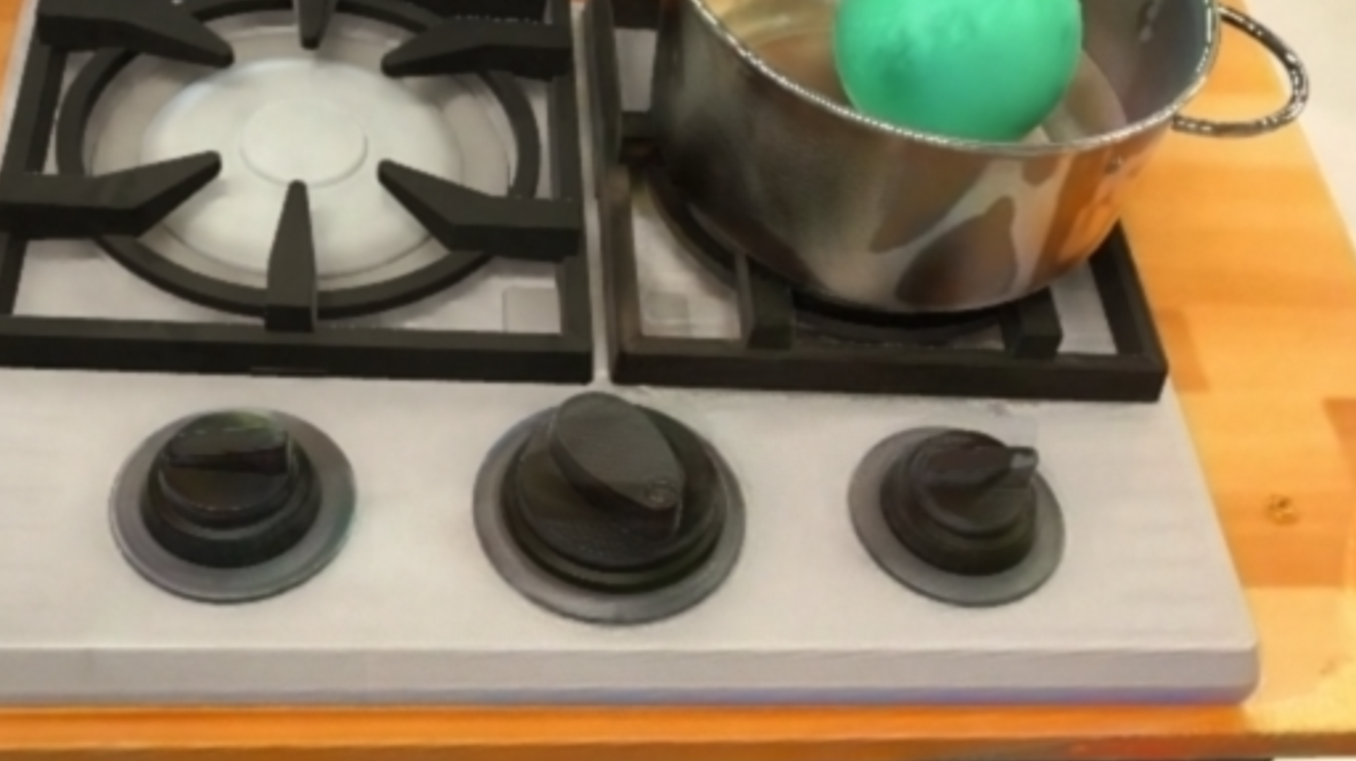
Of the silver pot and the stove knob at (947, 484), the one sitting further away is the silver pot.
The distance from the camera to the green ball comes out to 39 cm.
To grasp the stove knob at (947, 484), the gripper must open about 3 cm.
